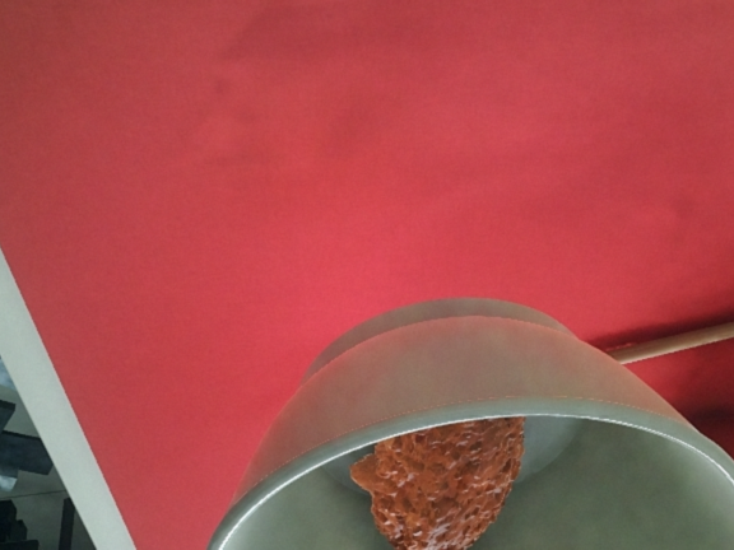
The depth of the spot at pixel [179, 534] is 51.5 cm.
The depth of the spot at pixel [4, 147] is 33.2 cm.
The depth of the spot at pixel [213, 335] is 40.9 cm.
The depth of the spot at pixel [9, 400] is 159.5 cm.
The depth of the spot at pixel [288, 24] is 31.1 cm.
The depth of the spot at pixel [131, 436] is 45.2 cm.
